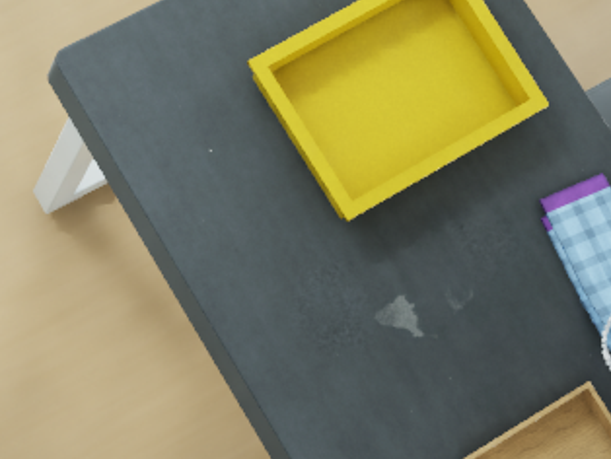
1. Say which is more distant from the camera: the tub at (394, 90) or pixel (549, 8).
Pixel (549, 8).
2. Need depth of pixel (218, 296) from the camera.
14.5 ft.
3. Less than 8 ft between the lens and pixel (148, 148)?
No.
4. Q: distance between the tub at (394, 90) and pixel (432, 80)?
0.2 ft.
